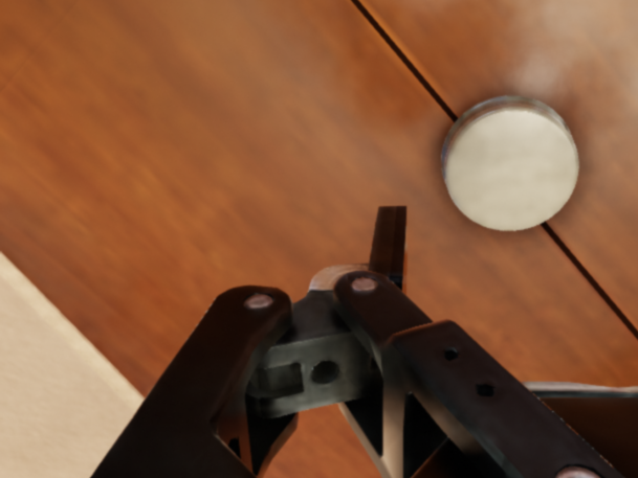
**Question:** Estimate the distance from the camera to the metal lid. Round it. Tell me briefly.
**Answer:** I'd say 21cm.

**Question:** Edge to edge, how wide is the metal lid? Round it. Tell me briefly.
**Answer:** Somewhere near 4cm.

